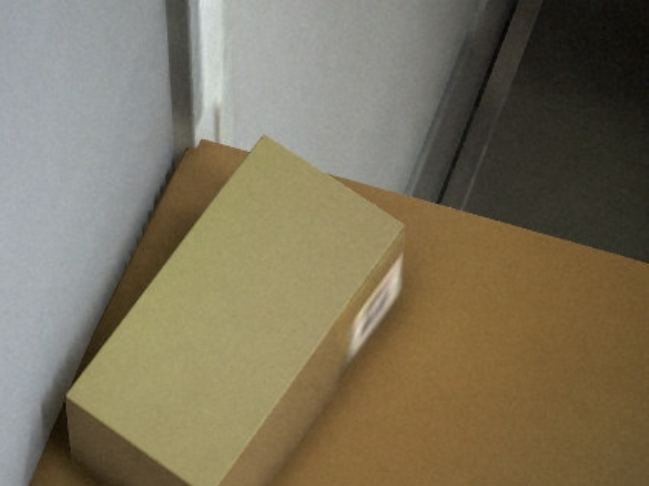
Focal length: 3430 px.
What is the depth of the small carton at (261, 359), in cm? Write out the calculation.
True size ≈ 8.8 cm
Edge pixels: (152, 280), (325, 406)
Apparent size = √((325 - 152)² + (406 - 280)²) = 214 px
Depth = focal length · true size / apparent size = 3430 · 8.8 / 214 = 141.0 cm
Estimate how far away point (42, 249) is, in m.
1.307
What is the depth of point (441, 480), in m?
1.373
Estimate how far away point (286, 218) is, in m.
1.385
